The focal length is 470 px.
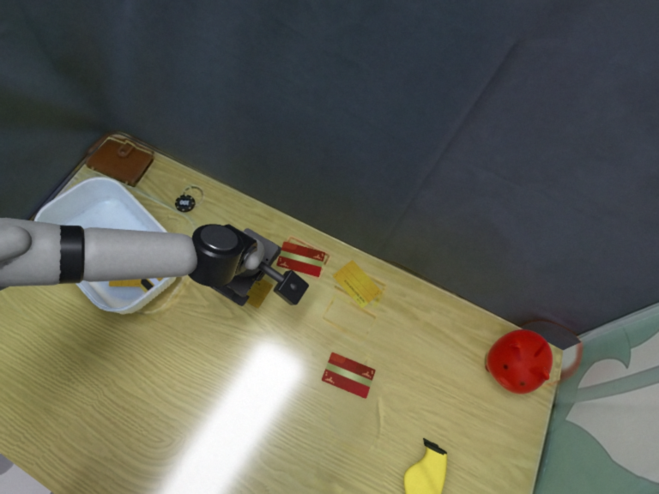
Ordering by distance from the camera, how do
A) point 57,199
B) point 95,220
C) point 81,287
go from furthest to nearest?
point 95,220
point 57,199
point 81,287

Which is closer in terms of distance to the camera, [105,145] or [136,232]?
[136,232]

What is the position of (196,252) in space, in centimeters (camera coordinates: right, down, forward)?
(-16.0, 0.7, 56.2)

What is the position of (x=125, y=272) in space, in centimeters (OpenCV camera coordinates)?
(-22.8, 2.8, 52.1)

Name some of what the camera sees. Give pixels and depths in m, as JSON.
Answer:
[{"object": "red piggy bank", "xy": [515, 370], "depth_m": 0.797}, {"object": "yellow credit card", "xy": [347, 275], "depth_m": 0.916}, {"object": "brown wallet", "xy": [125, 160], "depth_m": 0.938}, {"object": "red credit card", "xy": [350, 375], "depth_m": 0.838}]

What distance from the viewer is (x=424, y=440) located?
80.9 centimetres

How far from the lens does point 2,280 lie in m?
0.462

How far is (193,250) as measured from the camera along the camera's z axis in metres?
0.560

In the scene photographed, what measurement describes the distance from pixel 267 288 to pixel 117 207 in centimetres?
33.3

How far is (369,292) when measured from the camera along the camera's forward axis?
90.8 cm

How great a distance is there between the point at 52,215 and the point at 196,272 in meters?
0.437

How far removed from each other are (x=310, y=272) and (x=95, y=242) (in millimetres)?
463

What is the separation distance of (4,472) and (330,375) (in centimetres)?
113.9

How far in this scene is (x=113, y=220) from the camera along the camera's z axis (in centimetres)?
89.6

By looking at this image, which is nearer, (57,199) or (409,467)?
(409,467)

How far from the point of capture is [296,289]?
2.422ft

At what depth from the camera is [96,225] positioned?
0.888 metres

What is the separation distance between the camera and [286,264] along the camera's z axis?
0.908 metres
